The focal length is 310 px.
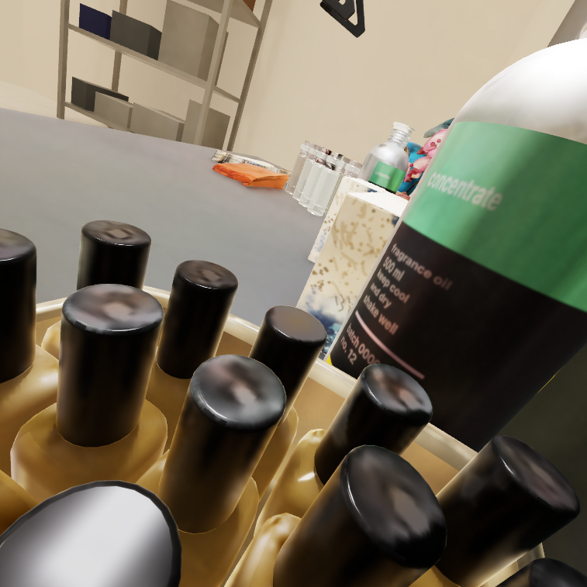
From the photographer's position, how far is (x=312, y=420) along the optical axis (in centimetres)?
10.0

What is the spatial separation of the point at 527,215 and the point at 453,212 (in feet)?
0.056

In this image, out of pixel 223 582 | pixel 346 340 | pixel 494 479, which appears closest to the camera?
pixel 494 479

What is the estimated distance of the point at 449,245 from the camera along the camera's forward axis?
8.6 centimetres

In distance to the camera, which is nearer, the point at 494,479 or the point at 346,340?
the point at 494,479

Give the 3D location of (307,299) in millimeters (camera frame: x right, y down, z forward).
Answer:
(8, 4, 179)

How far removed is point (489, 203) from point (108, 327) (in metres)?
0.089

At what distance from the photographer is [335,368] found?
10.0cm

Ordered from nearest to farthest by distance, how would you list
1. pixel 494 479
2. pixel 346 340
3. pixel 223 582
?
pixel 494 479 < pixel 223 582 < pixel 346 340

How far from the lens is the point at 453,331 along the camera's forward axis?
8.7 cm

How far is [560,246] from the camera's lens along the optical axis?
0.238ft

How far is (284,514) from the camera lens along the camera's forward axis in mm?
66

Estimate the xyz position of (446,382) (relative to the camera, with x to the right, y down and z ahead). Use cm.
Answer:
(4.6, 2.7, 9.2)

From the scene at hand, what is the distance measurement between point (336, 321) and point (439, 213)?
97 millimetres

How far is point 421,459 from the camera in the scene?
3.49 inches

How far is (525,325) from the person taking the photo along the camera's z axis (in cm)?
8.0

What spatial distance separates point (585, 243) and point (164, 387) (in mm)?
108

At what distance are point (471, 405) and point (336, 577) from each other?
71 millimetres

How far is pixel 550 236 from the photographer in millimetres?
73

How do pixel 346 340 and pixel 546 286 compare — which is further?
pixel 346 340

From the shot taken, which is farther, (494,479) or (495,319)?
(495,319)

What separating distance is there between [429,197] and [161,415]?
96mm

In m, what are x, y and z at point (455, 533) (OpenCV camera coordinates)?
(0.033, 0.048, 0.062)
